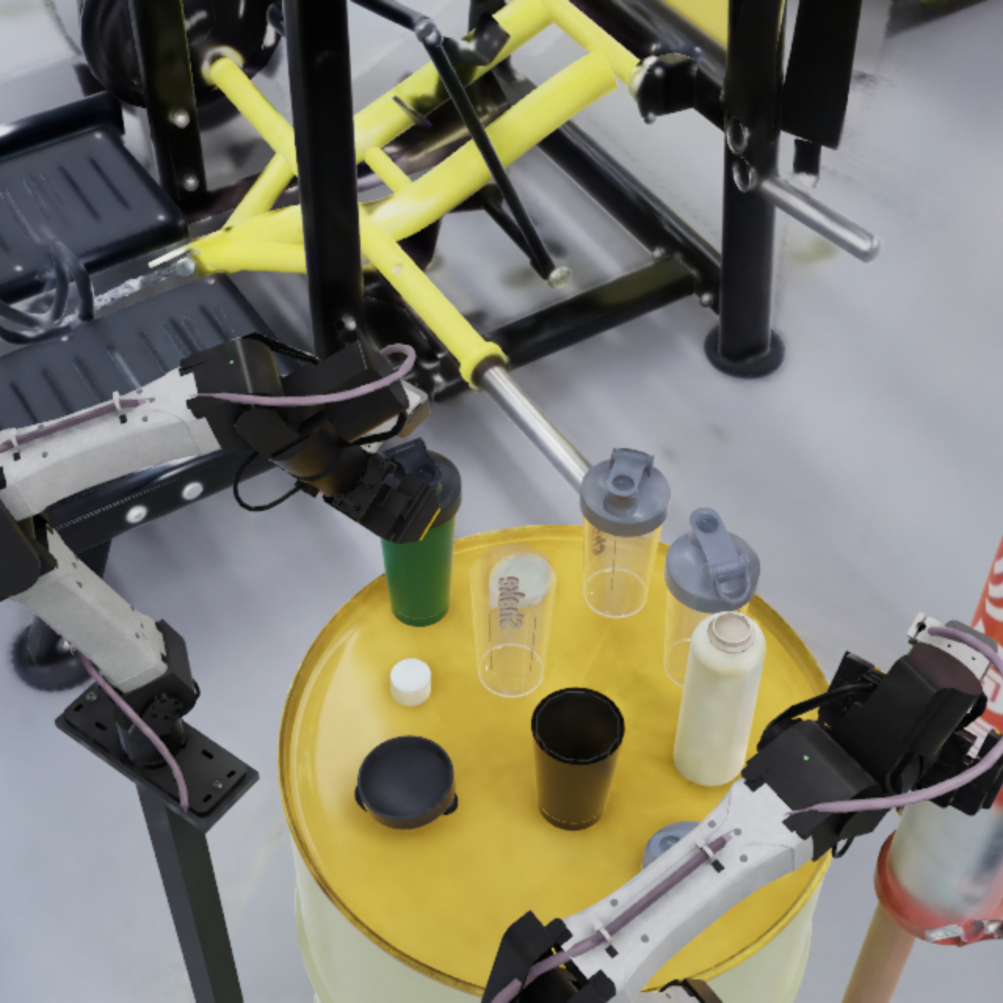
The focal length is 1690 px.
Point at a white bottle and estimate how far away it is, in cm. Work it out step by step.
Location: (724, 706)
Edges: (683, 691), (755, 705)
Size in pixels = √((755 - 683)² + (705 - 691)²) = 73 px
Physical size ≈ 6.9 cm
Depth = focal length × physical size / size in pixels = 1690 × 6.9 / 73 = 159.7 cm
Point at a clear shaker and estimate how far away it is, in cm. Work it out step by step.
Location: (521, 615)
Edges: (473, 620), (551, 620)
Size in pixels = 551 - 473 = 78 px
Physical size ≈ 7.8 cm
Depth = focal length × physical size / size in pixels = 1690 × 7.8 / 78 = 169.0 cm
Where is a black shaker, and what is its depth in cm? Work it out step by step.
Location: (566, 743)
Edges: (578, 686), (578, 830)
Size in pixels = 830 - 686 = 144 px
Physical size ≈ 14.8 cm
Depth = focal length × physical size / size in pixels = 1690 × 14.8 / 144 = 173.7 cm
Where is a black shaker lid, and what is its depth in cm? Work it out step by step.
Location: (400, 792)
Edges: (358, 805), (451, 761)
Size in pixels = √((451 - 358)² + (805 - 761)²) = 103 px
Physical size ≈ 10.0 cm
Depth = focal length × physical size / size in pixels = 1690 × 10.0 / 103 = 164.1 cm
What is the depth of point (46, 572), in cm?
143.7
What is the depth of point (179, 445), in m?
1.377
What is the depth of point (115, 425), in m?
1.363
